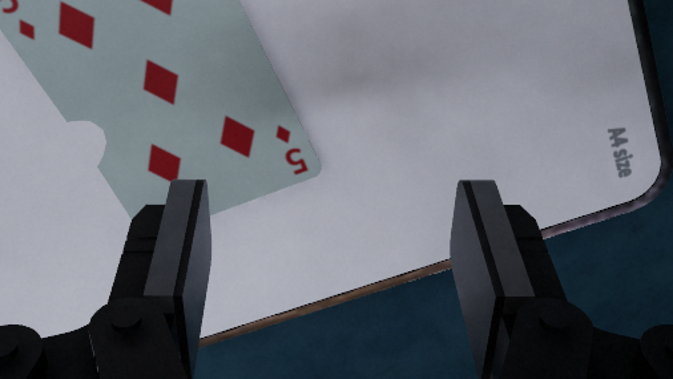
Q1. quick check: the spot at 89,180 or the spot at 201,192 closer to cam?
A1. The spot at 201,192, it seems.

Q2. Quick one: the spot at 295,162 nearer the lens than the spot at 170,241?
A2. no

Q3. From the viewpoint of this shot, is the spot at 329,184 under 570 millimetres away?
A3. yes

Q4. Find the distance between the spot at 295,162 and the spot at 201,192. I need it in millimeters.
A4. Best guess: 66 millimetres.

